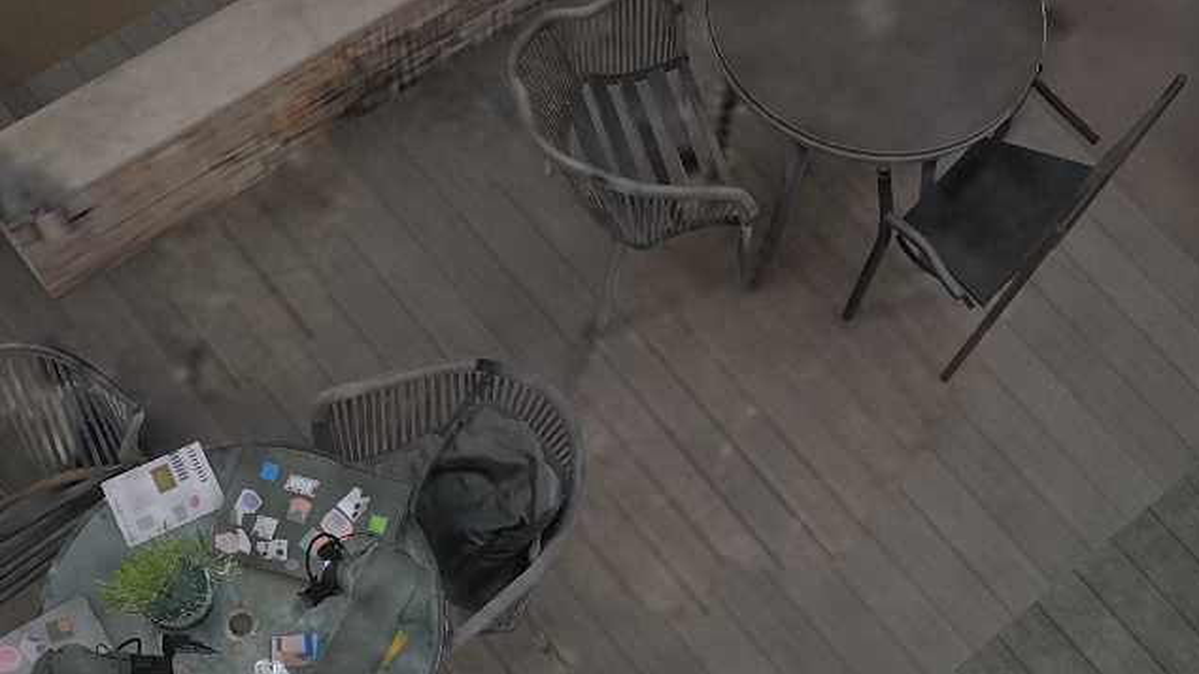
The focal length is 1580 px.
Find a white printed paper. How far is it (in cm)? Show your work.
Position in the image: (176, 499)
Edge pixels: (115, 515), (213, 472)
Size in pixels = √((213 - 115)² + (515 - 472)²) = 107 px
True size ≈ 20.5 cm
Distance from the camera = focal length × true size / size in pixels = 1580 × 20.5 / 107 = 302.7 cm
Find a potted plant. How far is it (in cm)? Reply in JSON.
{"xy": [165, 601], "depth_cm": 300.8}
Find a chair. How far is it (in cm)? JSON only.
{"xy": [19, 478], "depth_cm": 341.2}
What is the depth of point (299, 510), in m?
3.154
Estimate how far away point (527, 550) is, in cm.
325.8
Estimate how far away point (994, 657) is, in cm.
396.1
